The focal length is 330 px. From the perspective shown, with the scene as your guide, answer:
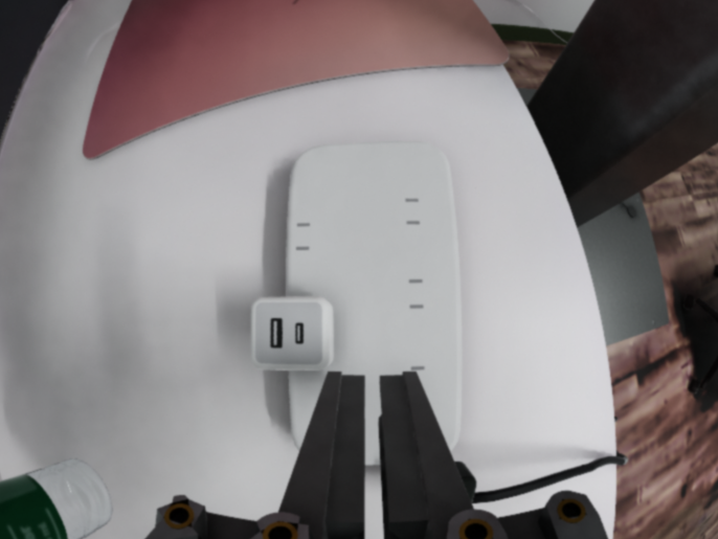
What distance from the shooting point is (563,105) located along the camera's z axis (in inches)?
10.88

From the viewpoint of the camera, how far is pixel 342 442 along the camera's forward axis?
73mm

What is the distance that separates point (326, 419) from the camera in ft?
0.263

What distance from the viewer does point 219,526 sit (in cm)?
4.5

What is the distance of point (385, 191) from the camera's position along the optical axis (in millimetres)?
172

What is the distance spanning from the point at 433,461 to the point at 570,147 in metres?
0.347

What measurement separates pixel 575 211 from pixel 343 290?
374mm

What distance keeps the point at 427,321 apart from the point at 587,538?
0.418 feet

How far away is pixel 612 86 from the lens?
198mm

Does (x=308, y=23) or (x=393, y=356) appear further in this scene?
(x=308, y=23)

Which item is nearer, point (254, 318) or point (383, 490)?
point (383, 490)

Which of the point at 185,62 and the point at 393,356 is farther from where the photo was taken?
the point at 185,62

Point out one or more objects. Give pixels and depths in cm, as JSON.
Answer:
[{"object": "white charger", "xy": [298, 344], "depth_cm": 13.4}, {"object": "black power cord", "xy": [503, 492], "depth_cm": 12.8}]

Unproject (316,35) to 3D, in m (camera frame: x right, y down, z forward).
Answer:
(-0.037, -0.201, 0.234)

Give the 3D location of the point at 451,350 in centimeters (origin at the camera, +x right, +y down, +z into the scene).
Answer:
(4.6, 4.0, 15.6)

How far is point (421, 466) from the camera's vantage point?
2.48 inches

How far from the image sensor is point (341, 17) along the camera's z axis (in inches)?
9.41

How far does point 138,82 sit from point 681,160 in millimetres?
548
